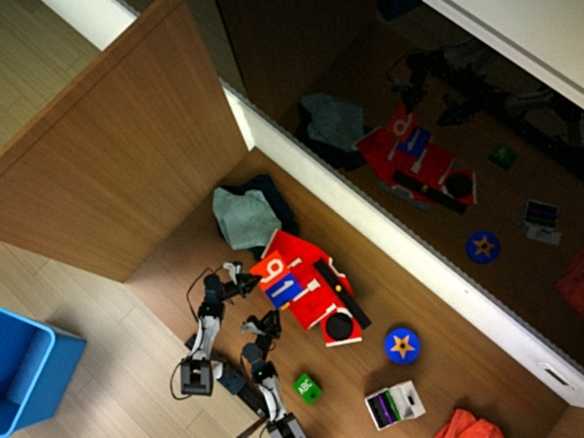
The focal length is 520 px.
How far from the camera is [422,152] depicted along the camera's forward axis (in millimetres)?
1146

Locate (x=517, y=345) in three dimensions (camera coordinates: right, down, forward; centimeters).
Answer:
(78.8, 44.4, 181.1)

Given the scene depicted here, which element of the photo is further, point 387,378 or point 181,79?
point 387,378

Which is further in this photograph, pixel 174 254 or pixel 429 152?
pixel 174 254

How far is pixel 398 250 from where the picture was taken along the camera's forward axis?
1.955 meters

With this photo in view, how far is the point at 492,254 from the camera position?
4.337 feet

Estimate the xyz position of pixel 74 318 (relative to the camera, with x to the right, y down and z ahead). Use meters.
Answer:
(-1.210, 0.554, 2.922)

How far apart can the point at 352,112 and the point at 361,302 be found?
3.354 ft

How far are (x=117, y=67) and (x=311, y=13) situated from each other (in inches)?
21.52

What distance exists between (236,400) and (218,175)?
1.254 metres

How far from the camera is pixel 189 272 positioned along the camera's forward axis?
216.6cm

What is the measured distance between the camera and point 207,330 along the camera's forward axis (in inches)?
67.41

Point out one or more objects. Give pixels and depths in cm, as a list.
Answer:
- letter box [309, 390]: 196.0 cm
- board [318, 311]: 196.7 cm
- dark navy clothes [286, 215]: 215.2 cm
- round lid [397, 342]: 199.7 cm
- plate [274, 263]: 190.9 cm
- grey-green cloth [238, 222]: 212.3 cm

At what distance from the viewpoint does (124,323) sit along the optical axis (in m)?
2.892

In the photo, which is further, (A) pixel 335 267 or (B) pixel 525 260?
(A) pixel 335 267

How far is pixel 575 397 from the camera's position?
179.6cm

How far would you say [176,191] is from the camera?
6.564 ft

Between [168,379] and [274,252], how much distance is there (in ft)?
4.270
